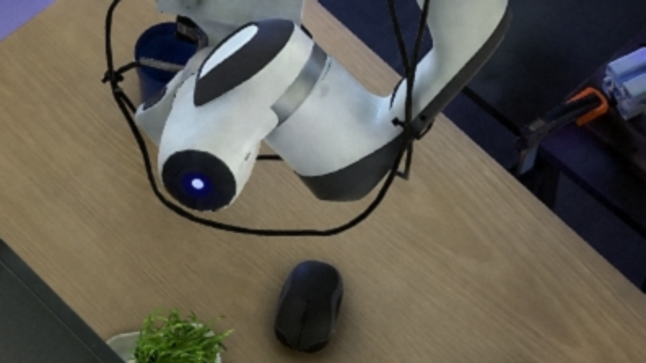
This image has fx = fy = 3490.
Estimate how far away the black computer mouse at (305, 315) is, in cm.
356.4
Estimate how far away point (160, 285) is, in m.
3.42
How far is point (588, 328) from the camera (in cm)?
341.0
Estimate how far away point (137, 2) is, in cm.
358.9
